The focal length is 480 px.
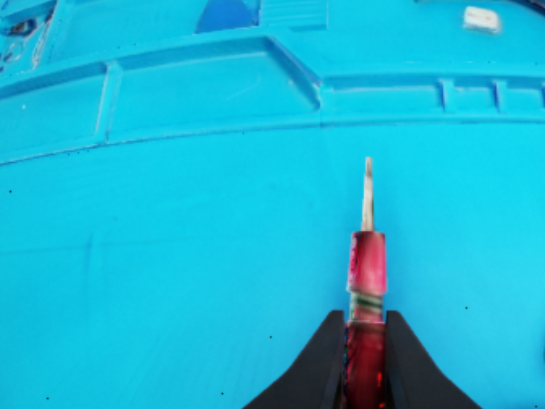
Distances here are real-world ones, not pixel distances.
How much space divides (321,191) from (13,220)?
118 millimetres

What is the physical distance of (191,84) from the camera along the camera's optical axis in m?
0.17

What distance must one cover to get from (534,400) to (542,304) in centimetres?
2.9

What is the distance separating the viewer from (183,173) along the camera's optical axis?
0.528 ft

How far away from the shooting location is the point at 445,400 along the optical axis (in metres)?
0.06

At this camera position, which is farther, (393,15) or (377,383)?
(393,15)

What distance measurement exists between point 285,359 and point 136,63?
0.12 m

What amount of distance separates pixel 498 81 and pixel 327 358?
11.6 centimetres

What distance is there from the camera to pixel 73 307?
154mm

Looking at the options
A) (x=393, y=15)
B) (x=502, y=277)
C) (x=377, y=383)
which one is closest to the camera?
(x=377, y=383)

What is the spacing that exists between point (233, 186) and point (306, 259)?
0.03 meters

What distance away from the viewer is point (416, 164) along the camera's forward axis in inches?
5.80

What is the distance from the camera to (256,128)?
0.16m

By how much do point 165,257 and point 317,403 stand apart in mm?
96

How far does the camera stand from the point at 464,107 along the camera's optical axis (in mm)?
151

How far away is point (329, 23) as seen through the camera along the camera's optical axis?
17.0cm

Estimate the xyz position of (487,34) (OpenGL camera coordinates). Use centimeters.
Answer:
(7.6, 6.5, -15.8)

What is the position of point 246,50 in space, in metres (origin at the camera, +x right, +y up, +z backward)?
(-0.011, 0.056, -0.171)

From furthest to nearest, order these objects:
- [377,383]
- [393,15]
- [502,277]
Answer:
[393,15]
[502,277]
[377,383]

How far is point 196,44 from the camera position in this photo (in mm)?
168

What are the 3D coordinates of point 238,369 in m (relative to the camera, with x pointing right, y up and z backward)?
(-0.011, -0.048, -0.137)

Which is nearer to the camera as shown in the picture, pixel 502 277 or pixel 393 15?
pixel 502 277

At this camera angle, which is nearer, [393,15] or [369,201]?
[369,201]
